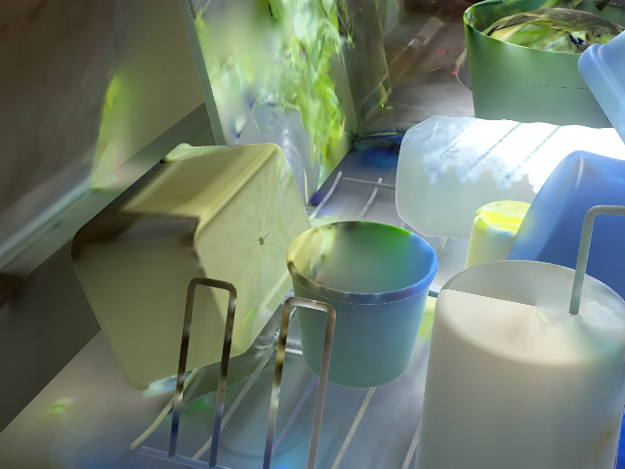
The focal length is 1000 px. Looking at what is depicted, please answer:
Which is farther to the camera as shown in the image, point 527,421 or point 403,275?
point 403,275

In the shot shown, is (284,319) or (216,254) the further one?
(216,254)

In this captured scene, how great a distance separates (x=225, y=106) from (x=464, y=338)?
0.923 feet

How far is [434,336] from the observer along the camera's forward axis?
1.211 ft

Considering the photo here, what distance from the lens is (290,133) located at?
0.672m

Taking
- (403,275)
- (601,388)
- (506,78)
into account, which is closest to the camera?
(601,388)

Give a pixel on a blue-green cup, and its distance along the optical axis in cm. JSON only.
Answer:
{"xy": [388, 274], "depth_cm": 52.9}

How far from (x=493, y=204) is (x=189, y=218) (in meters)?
0.182

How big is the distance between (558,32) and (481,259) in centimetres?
22.1

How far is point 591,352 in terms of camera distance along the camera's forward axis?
0.341 m

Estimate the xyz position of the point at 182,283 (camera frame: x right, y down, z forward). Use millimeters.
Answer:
(-61, 23, 468)

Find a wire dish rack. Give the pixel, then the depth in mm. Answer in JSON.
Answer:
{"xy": [312, 448], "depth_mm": 432}

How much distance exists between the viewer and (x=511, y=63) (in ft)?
2.206

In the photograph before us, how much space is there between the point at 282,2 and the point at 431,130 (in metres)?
0.140

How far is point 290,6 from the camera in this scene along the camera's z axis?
2.235ft

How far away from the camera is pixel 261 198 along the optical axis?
0.525 m

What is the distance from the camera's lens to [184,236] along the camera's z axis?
0.462 m

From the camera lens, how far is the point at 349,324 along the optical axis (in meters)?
0.473

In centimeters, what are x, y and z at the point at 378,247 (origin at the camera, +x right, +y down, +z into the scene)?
(3.5, 0.7, 52.6)
